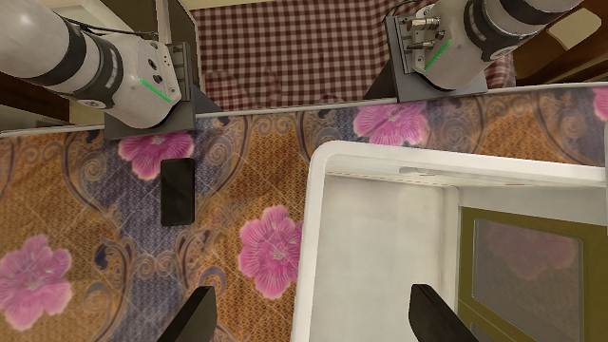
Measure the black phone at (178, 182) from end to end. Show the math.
Actual size ~ 17.0 cm
Edges: (178, 158), (178, 225)
Size in pixels = 225 - 158 = 67 px
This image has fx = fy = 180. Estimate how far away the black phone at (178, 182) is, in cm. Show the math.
Distance = focal length * actual size / size in pixels = 180 * 17.0 / 67 = 45.7 cm
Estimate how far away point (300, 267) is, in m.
0.16
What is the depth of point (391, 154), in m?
0.17
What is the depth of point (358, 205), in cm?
44.1
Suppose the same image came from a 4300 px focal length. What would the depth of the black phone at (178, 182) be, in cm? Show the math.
Distance = focal length * actual size / size in pixels = 4300 * 17.0 / 67 = 1091.0 cm
